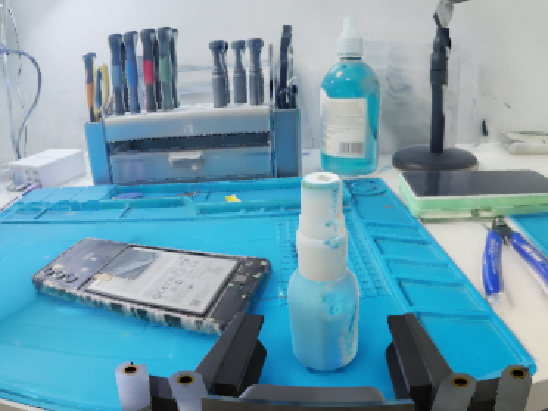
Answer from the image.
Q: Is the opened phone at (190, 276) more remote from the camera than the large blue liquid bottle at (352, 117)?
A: No.
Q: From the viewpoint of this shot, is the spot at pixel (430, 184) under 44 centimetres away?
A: Yes.
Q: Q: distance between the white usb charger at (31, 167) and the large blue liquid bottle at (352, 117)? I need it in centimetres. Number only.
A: 42.1
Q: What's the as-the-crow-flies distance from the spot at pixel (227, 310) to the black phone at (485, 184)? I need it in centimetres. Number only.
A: 26.2
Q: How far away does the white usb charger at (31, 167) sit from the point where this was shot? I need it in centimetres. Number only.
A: 43.2
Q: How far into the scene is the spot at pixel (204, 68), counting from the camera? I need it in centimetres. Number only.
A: 48.7
